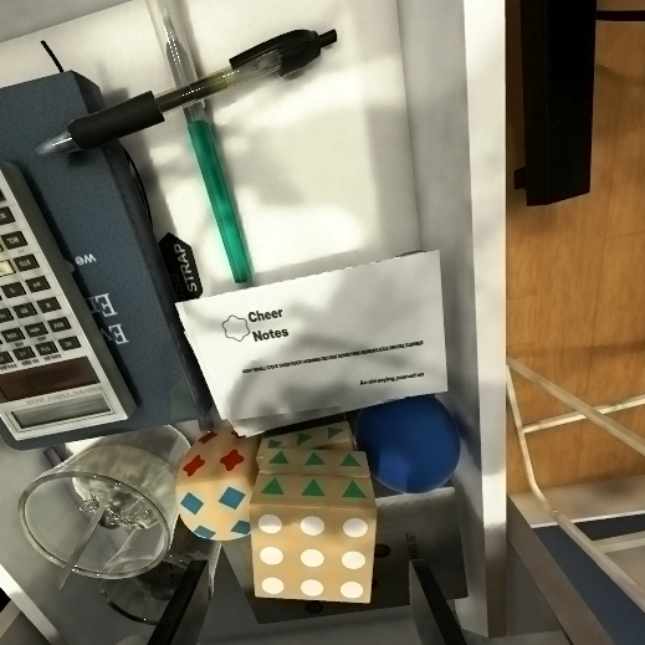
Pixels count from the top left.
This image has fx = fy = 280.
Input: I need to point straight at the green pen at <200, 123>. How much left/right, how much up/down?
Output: left: 2.1 inches / up: 8.1 inches
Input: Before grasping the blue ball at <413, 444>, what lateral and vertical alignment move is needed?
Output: right: 2.2 inches / up: 1.7 inches
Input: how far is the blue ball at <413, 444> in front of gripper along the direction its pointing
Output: about 0.8 inches
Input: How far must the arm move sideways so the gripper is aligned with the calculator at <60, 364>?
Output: left: 5.2 inches
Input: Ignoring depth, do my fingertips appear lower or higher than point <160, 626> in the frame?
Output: higher
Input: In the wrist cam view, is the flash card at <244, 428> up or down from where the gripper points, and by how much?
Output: up: 1.6 inches
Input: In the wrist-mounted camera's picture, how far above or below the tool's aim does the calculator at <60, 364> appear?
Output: up: 3.3 inches
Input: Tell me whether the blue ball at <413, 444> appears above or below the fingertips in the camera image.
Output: above
